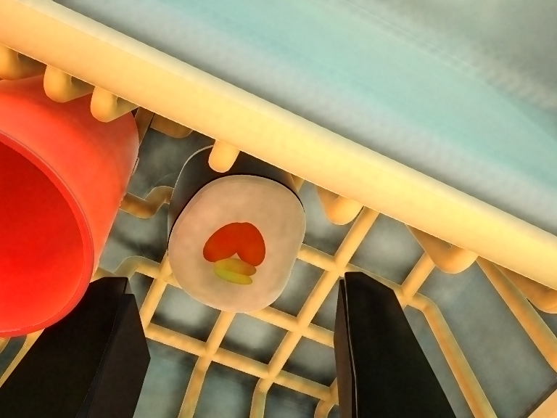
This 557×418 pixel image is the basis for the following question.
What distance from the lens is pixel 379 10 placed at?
0.446ft

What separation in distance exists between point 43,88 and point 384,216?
4.17 inches

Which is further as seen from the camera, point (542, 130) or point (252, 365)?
point (252, 365)

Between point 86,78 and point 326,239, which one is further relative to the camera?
point 326,239

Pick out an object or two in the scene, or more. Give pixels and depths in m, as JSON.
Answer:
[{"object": "yellow dish rack", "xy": [216, 113], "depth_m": 0.086}]

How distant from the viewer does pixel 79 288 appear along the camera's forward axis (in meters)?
0.089

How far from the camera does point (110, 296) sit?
0.109m

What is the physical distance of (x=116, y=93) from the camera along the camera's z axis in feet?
0.283

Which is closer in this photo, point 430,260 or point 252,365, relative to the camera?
point 430,260

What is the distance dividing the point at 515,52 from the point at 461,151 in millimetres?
61

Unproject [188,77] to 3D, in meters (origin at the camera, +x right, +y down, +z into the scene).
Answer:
(-0.015, -0.022, 0.085)

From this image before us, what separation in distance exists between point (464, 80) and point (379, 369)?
0.078 m

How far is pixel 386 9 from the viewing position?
0.136m

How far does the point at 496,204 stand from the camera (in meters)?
0.103

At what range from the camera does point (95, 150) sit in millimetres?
96

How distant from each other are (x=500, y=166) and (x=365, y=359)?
0.149ft

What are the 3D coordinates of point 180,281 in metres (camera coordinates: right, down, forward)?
(-0.024, 0.018, 0.127)

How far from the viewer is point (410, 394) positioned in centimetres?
8.8
